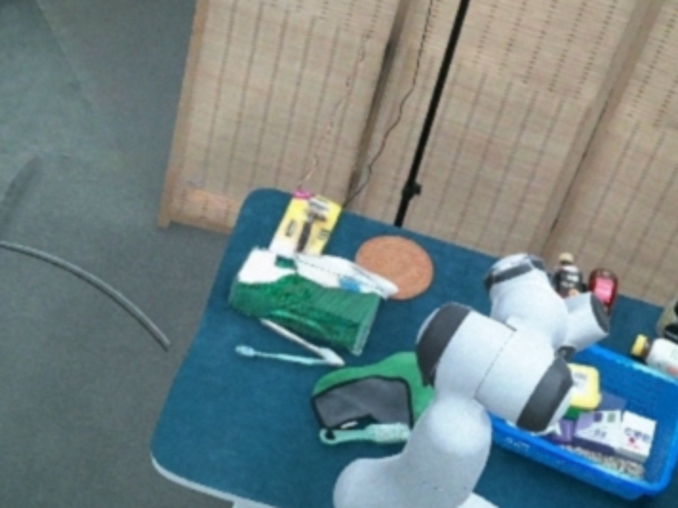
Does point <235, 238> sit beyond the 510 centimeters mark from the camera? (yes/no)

no

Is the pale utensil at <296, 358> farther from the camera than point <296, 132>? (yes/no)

no

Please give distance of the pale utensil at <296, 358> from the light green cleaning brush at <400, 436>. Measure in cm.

24 centimeters

